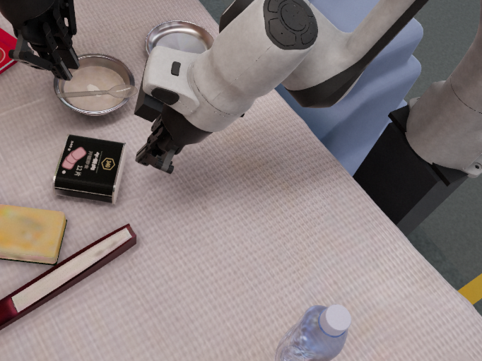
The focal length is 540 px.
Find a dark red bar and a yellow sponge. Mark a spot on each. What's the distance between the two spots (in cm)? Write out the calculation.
Dark red bar: at (88, 258), depth: about 76.6 cm
Yellow sponge: at (44, 228), depth: about 77.4 cm
Difference across the image: about 7.7 cm
Depth difference = 77.4 - 76.6 = 0.8 cm
Straight-line distance = sqrt(difference across the image^2 + depth difference^2) = sqrt(7.7^2 + 0.8^2) = 7.7 cm
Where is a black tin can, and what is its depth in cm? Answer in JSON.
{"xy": [60, 191], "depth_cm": 81.5}
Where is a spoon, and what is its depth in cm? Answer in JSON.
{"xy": [121, 93], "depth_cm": 91.1}
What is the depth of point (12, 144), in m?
0.879
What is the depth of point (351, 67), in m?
0.630
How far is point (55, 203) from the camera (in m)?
0.832
